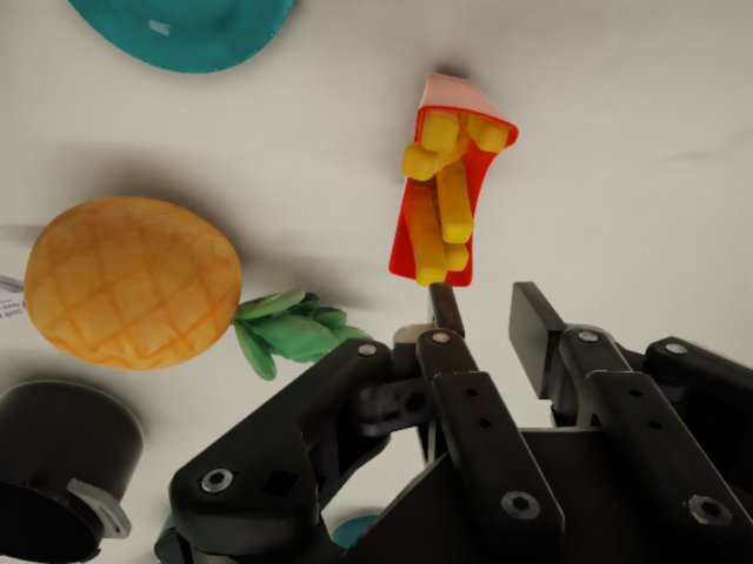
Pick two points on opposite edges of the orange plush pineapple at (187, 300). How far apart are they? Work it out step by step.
Physical size: about 7.6 cm
Edges: (183, 363), (193, 212)
Size in pixels = sqrt((193 - 183)^2 + (363 - 212)^2) = 151 px
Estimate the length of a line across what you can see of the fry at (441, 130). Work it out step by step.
Physical size: about 1.2 cm
Edges: (423, 128), (457, 133)
Size in pixels = sqrt((457 - 423)^2 + (133 - 128)^2) = 34 px
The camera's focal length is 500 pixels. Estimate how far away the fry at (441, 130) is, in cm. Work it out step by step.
Depth = focal length * physical size / size in pixels = 500 * 1.2 / 34 = 17.6 cm
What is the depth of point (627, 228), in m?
0.28
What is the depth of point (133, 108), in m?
0.24
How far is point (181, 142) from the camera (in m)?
0.25
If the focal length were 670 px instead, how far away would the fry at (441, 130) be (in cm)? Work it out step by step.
Depth = focal length * physical size / size in pixels = 670 * 1.2 / 34 = 23.6 cm
